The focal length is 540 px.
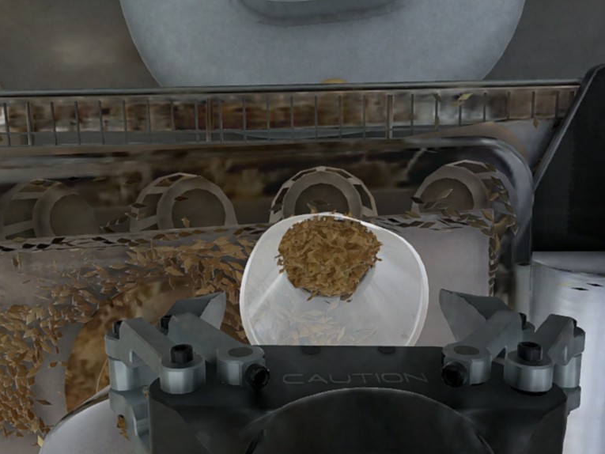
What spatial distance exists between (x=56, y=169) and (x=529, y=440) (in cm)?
31.9

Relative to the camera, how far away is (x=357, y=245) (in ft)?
0.87

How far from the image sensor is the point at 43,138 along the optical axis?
0.97m

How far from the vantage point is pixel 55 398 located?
311 millimetres

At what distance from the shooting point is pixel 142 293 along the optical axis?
11.30 inches

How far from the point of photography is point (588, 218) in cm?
37.6

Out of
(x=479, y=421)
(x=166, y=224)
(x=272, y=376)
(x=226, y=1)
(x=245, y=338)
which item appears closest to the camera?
(x=479, y=421)

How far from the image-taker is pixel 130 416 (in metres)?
0.15

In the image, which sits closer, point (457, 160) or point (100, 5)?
point (457, 160)

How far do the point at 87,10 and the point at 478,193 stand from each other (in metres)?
0.82

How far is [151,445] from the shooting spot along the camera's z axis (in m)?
0.12

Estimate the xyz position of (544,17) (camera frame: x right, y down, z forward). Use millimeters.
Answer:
(417, -362, 935)

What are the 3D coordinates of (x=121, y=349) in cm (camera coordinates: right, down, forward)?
(-5.0, 3.4, 15.0)

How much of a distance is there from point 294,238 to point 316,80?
1.562 ft

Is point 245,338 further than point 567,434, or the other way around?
point 567,434

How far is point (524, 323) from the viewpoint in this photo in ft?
0.52

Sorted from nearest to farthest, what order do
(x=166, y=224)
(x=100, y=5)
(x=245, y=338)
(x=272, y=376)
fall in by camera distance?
(x=272, y=376), (x=245, y=338), (x=166, y=224), (x=100, y=5)

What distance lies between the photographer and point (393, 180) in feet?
1.12

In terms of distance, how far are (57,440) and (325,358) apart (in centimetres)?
13.2

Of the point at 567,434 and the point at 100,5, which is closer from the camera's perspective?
the point at 567,434

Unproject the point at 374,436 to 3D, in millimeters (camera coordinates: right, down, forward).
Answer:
(10, 30, 78)

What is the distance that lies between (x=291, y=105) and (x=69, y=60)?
2.359ft

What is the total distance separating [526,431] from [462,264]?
0.641 feet
